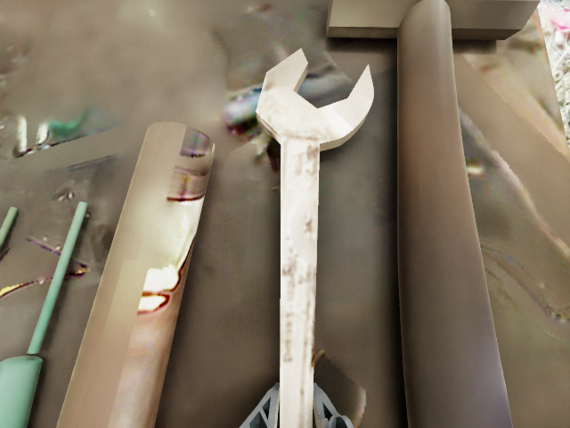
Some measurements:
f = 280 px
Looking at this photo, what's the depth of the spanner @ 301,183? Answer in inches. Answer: 5 inches
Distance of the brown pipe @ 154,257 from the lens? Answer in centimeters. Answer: 11 centimeters
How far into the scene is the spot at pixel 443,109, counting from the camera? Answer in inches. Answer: 5 inches
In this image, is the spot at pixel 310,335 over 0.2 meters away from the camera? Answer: Nope
